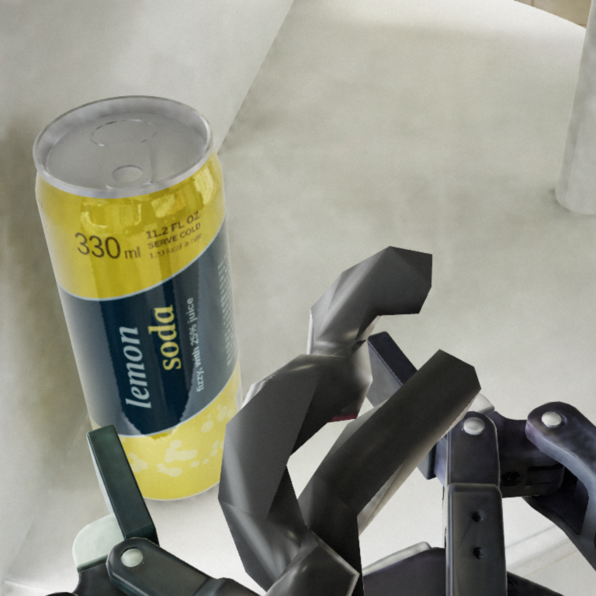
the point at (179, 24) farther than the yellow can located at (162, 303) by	16 cm
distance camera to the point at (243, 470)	9 cm
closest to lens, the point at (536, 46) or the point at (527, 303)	the point at (527, 303)
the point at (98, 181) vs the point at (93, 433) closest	the point at (93, 433)
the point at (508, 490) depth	24 cm
